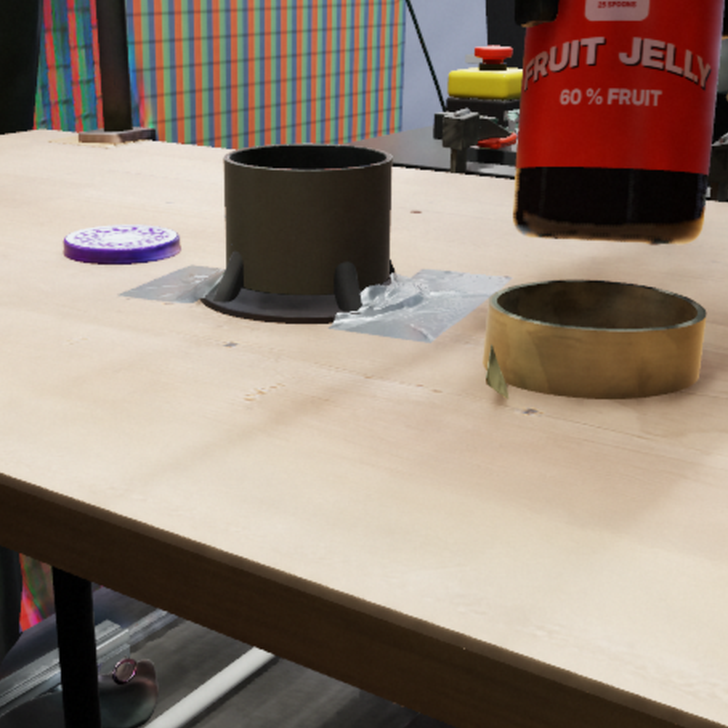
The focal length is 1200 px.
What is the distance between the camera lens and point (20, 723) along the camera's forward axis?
55.95 inches

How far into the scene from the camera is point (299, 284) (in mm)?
546

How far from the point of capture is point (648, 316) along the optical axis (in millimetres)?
507

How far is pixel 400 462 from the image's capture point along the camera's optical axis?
38.9 cm

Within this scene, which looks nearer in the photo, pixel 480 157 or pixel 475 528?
pixel 475 528

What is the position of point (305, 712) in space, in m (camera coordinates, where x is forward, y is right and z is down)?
(1.708, -0.084, 0.502)

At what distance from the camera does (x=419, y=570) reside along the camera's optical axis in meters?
0.319

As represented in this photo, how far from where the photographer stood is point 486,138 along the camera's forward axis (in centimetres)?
106.9

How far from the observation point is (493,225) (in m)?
0.750

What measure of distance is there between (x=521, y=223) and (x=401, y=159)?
0.675 metres

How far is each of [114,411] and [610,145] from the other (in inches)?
7.88

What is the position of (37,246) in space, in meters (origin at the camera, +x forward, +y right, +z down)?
(0.683, -0.188, -0.068)

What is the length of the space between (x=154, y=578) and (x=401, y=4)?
6.052 feet

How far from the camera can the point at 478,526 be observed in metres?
0.345

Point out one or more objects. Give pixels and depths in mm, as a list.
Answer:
- dark jar (648, 153): 431 mm
- black cup holder (302, 228): 538 mm

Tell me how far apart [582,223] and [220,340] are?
16.4 cm

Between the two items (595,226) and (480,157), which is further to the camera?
(480,157)

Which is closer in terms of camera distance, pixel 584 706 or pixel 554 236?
pixel 584 706
